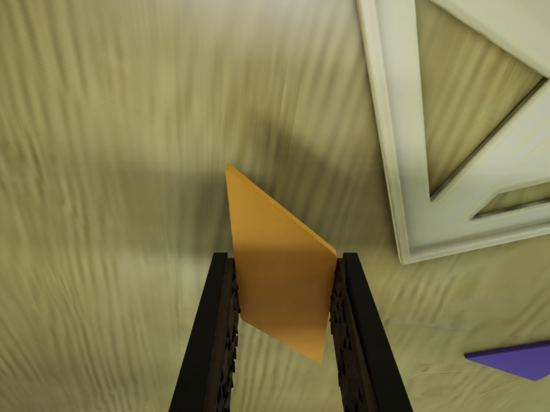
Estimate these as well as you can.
Find the distance between the purple medium triangle at pixel (531, 354) and the camera. Answer in a sentence.
In this image, the depth of the purple medium triangle at pixel (531, 354) is roughly 194 millimeters.
Does pixel (228, 306) sit beyond the 200 millimeters mark from the camera?
No.
In this picture, how far from the camera is the orange parallelogram at pixel (286, 285)? Answer in a sentence.
By my estimate, the orange parallelogram at pixel (286, 285) is 105 millimeters from the camera.
Distance of pixel (196, 402) from the lens? Answer in a sentence.
Pixel (196, 402) appears at a camera distance of 69 millimeters.
Which one is closer to the lens, pixel (271, 244) or pixel (479, 182), in this image? Answer in a sentence.
Of the two, pixel (271, 244) and pixel (479, 182), the one nearest the camera is pixel (271, 244).
